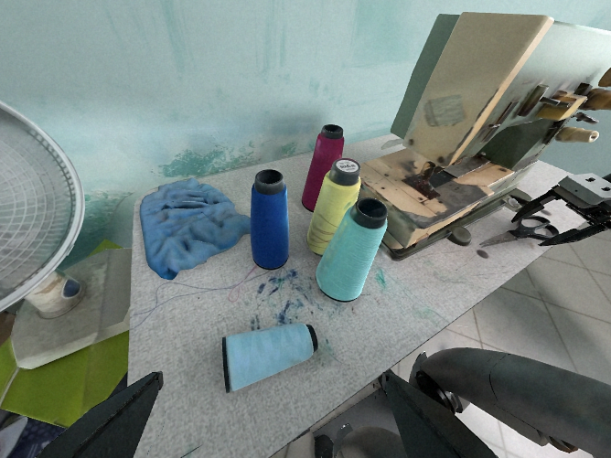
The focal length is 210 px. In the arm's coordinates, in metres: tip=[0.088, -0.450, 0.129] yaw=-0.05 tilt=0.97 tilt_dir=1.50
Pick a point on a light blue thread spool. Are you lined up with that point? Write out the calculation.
Light blue thread spool: at (244, 364)
Going straight down, the gripper lands at: (271, 410)
Gap right in the image ≈ -0.029 m
Gap up in the image ≈ 0.033 m
Image right, in the arm's axes = (cos(yaw), sin(yaw)) = (cos(-0.05), sin(-0.05)) = (0.999, -0.050)
Image up, in the arm's axes = (-sin(yaw), cos(yaw)) = (0.050, 0.999)
Move = gap right × image right + gap up × image up = -0.029 × (0.999, -0.050) + 0.033 × (0.050, 0.999) = (-0.027, 0.034) m
Goal = tip + move = (0.088, -0.450) + (-0.027, 0.034) = (0.061, -0.416) m
Length of the move = √((-0.027)² + 0.034²) = 0.043 m
Lined up (within 0.02 m)? 0.043 ≥ 0.02, so no
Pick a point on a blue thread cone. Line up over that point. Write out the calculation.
Blue thread cone: at (273, 254)
Going straight down, the gripper lands at: (271, 410)
Gap right in the image ≈ -0.002 m
Gap up in the image ≈ 0.165 m
Image right, in the arm's axes = (cos(yaw), sin(yaw)) = (cos(-0.05), sin(-0.05)) = (0.999, -0.050)
Image up, in the arm's axes = (-sin(yaw), cos(yaw)) = (0.050, 0.999)
Move = gap right × image right + gap up × image up = -0.002 × (0.999, -0.050) + 0.165 × (0.050, 0.999) = (0.006, 0.165) m
Goal = tip + move = (0.088, -0.450) + (0.006, 0.165) = (0.094, -0.285) m
Length of the move = √(0.006² + 0.165²) = 0.165 m
Already lined up (within 0.02 m)? 0.165 ≥ 0.02, so no
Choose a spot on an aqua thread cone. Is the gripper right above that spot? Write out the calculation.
Aqua thread cone: at (351, 271)
Going straight down, the gripper lands at: (271, 410)
Gap right in the image ≈ 0.095 m
Gap up in the image ≈ 0.118 m
Image right, in the arm's axes = (cos(yaw), sin(yaw)) = (cos(-0.05), sin(-0.05)) = (0.999, -0.050)
Image up, in the arm's axes = (-sin(yaw), cos(yaw)) = (0.050, 0.999)
Move = gap right × image right + gap up × image up = 0.095 × (0.999, -0.050) + 0.118 × (0.050, 0.999) = (0.101, 0.113) m
Goal = tip + move = (0.088, -0.450) + (0.101, 0.113) = (0.189, -0.337) m
Length of the move = √(0.101² + 0.113²) = 0.152 m
Lined up (within 0.02 m)? 0.152 ≥ 0.02, so no
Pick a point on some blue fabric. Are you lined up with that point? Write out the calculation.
Blue fabric: at (177, 236)
Going straight down, the gripper lands at: (271, 410)
Gap right in the image ≈ -0.170 m
Gap up in the image ≈ 0.216 m
Image right, in the arm's axes = (cos(yaw), sin(yaw)) = (cos(-0.05), sin(-0.05)) = (0.999, -0.050)
Image up, in the arm's axes = (-sin(yaw), cos(yaw)) = (0.050, 0.999)
Move = gap right × image right + gap up × image up = -0.170 × (0.999, -0.050) + 0.216 × (0.050, 0.999) = (-0.159, 0.224) m
Goal = tip + move = (0.088, -0.450) + (-0.159, 0.224) = (-0.071, -0.226) m
Length of the move = √((-0.159)² + 0.224²) = 0.275 m
Lined up (within 0.02 m)? 0.275 ≥ 0.02, so no
